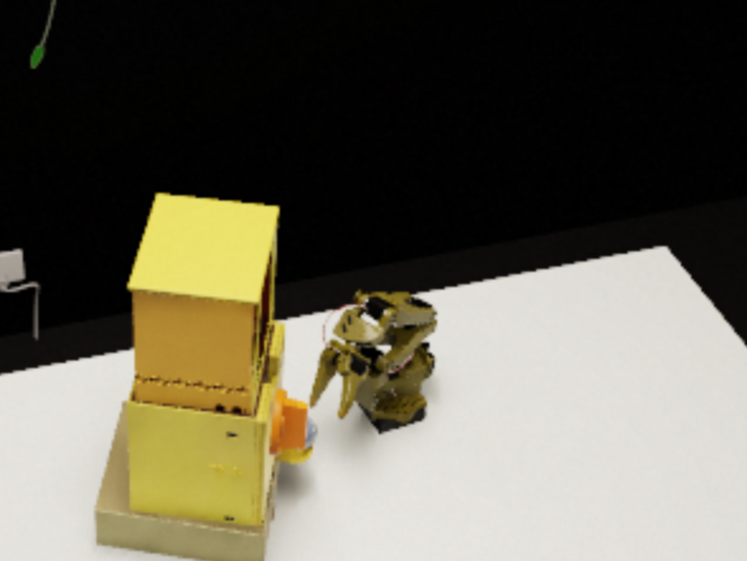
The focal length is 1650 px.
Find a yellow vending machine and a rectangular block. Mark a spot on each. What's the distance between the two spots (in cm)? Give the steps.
Yellow vending machine: pixel (214, 374), depth ≈ 205.7 cm
Rectangular block: pixel (219, 541), depth ≈ 222.9 cm
Gap across the image ≈ 23.6 cm
Depth gap = 222.9 - 205.7 = 17.2 cm
Total distance = √(gap across the image² + depth gap²) = √(23.6² + 17.2²) = 29.2 cm
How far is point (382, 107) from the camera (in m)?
3.634
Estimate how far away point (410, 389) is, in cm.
246.7
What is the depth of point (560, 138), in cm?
385.8
